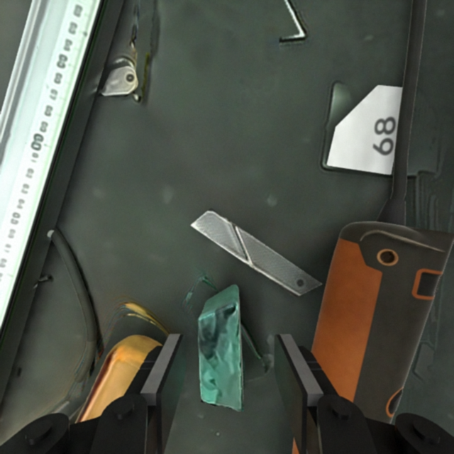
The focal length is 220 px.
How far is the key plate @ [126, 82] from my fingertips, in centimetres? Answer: 17.7 cm
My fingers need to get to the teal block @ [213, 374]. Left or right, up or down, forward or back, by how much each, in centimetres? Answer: 0.9 cm left, 2.3 cm down, 2.1 cm forward
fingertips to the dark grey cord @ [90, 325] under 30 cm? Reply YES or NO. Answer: YES
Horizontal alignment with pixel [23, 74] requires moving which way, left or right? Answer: left
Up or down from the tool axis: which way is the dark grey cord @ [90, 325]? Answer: down
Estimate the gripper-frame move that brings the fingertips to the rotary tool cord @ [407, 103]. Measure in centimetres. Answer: 9.0 cm right, 12.2 cm up, 1.8 cm forward
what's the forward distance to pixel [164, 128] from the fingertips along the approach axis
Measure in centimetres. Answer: 5.5 cm
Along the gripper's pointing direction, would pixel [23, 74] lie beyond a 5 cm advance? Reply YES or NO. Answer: NO
